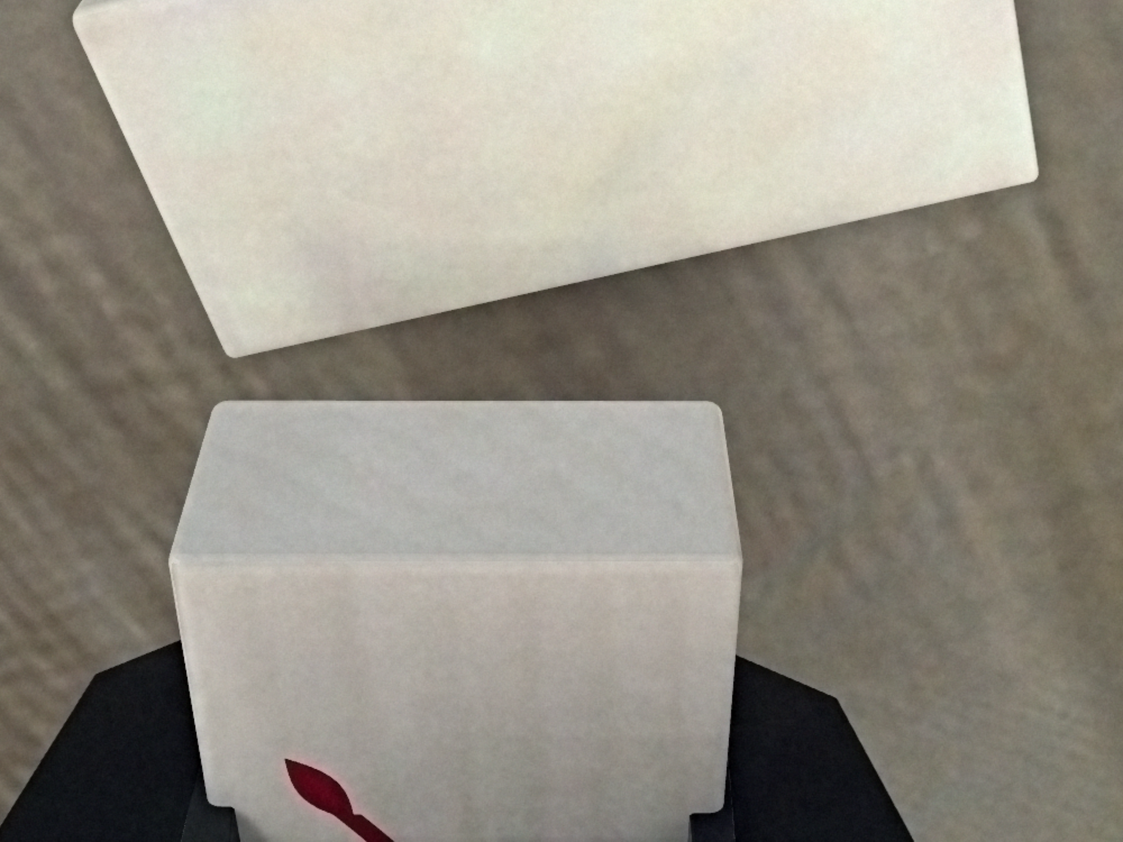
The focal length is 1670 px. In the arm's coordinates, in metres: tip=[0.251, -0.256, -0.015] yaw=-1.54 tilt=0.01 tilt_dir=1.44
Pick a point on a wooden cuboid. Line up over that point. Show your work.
Wooden cuboid: at (546, 80)
Where the gripper would land: (508, 325)
Gap right in the image ≈ 0.003 m
Gap up in the image ≈ 0.039 m
Image right, in the arm's axes = (cos(yaw), sin(yaw)) = (cos(-1.54), sin(-1.54)) = (0.031, -1.000)
Image up, in the arm's axes = (-sin(yaw), cos(yaw)) = (1.000, 0.031)
Move = gap right × image right + gap up × image up = 0.003 × (0.031, -1.000) + 0.039 × (1.000, 0.031) = (0.039, -0.002) m
Target = tip + move = (0.251, -0.256) + (0.039, -0.002) = (0.290, -0.258) m
Distance to move = √(0.039² + (-0.002)²) = 0.039 m
Lined up before moving (within 0.02 m)? 0.039 ≥ 0.02, so no
